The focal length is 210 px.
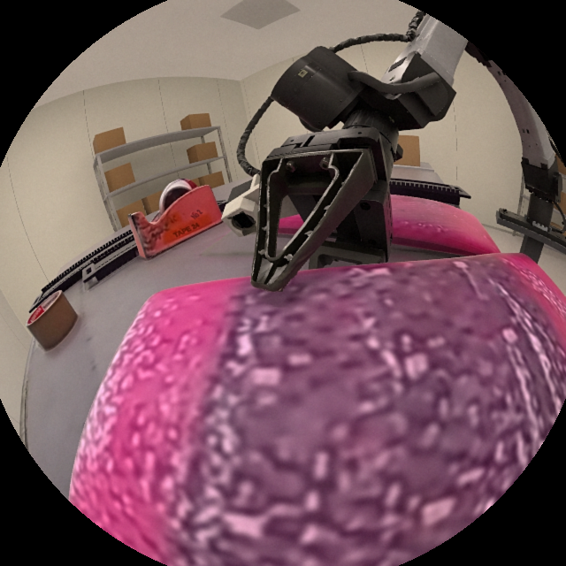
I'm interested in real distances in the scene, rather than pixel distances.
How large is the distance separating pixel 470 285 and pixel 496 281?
2.3 centimetres

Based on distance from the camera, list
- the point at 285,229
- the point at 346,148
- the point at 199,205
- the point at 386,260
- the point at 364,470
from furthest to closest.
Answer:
the point at 199,205, the point at 285,229, the point at 386,260, the point at 346,148, the point at 364,470

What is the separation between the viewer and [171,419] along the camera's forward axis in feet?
0.199

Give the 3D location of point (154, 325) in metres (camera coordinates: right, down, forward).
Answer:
(-0.074, 0.024, 0.104)

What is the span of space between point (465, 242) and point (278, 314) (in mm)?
228

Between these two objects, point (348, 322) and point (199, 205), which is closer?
point (348, 322)

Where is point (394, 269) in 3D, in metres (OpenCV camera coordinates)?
(0.060, -0.007, 0.101)

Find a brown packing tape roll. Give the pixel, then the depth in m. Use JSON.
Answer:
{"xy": [61, 318], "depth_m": 0.178}

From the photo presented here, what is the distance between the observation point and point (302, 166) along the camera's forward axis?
0.100 metres

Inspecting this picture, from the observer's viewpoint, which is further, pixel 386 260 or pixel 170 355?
pixel 386 260

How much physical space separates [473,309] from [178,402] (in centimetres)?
13.3

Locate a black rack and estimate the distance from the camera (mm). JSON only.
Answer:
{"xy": [102, 268], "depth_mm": 322}

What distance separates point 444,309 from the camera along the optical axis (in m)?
0.073

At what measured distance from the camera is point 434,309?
0.075m

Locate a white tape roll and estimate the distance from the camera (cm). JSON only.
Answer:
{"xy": [171, 188], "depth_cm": 35.5}

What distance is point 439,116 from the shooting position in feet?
0.366

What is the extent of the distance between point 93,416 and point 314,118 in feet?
0.844

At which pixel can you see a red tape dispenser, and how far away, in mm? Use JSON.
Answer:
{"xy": [201, 213], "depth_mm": 403}

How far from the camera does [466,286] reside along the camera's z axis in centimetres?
7.8

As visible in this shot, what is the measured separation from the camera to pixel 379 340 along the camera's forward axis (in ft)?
0.237

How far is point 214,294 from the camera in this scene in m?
0.115
